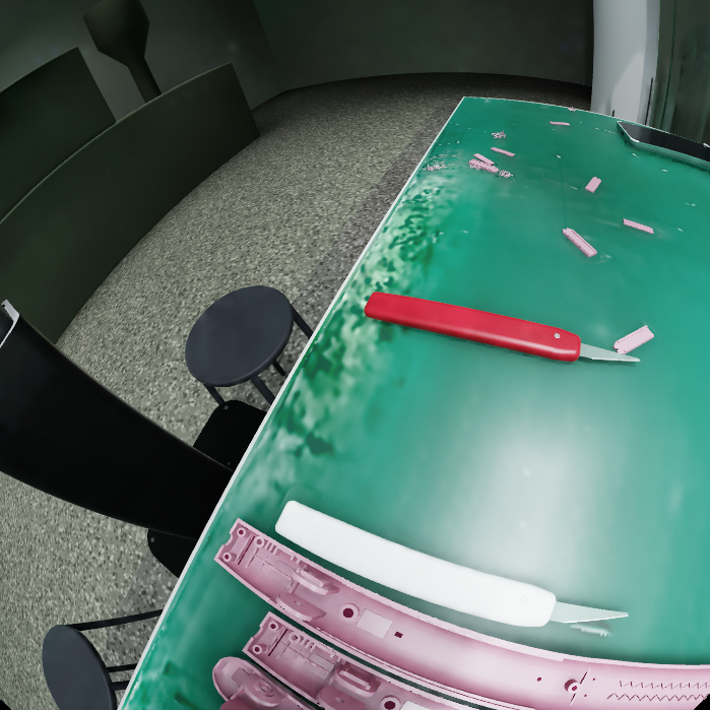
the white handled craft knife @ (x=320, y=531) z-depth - 5.0 inches.
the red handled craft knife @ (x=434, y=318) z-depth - 6.9 inches.
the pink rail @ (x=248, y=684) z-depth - 3.3 inches.
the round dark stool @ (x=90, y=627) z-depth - 19.6 inches.
